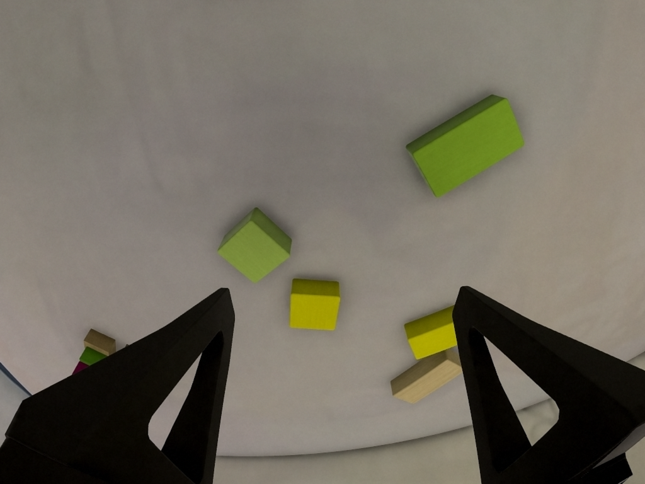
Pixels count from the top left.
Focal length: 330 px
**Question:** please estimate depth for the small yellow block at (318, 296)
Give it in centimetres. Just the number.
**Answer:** 18.1

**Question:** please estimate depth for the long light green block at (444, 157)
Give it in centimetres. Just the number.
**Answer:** 13.9

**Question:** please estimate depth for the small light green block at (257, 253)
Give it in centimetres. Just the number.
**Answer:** 16.4

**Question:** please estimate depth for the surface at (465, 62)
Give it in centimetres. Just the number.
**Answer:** 12.9

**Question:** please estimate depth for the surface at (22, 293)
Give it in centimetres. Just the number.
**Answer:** 20.5

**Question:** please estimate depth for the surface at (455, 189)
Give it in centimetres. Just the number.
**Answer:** 16.4

